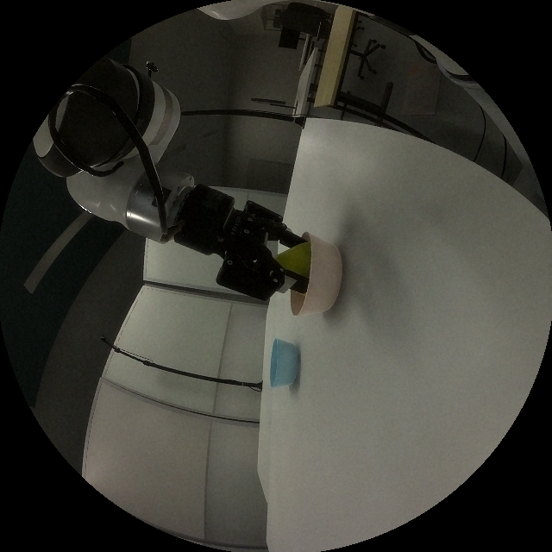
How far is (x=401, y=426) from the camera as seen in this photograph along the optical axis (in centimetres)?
8.0

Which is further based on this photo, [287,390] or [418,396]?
[287,390]

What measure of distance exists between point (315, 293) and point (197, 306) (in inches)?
62.35

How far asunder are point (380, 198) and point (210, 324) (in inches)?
61.48

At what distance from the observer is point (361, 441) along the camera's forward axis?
11.2 cm

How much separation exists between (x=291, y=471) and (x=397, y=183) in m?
0.49

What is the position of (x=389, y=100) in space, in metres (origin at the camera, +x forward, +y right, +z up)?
(0.953, 0.980, 1.516)

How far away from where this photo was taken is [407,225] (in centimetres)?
11.7

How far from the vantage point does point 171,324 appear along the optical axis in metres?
1.41

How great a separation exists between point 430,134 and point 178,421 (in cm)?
239.0

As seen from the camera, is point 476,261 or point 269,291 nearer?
point 476,261

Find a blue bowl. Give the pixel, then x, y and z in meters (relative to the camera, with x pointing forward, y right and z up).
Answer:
(287, 360), at (0.365, 0.024, -0.172)

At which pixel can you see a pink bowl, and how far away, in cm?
(322, 279), 21.4 cm

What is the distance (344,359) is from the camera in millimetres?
188

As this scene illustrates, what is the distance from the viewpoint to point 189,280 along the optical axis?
5.459 feet

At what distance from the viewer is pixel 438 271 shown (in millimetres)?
85

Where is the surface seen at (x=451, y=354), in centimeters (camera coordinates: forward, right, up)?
(6.5, 9.2, -4.1)

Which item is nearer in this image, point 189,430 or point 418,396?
point 418,396

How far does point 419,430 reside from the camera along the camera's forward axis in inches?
2.55
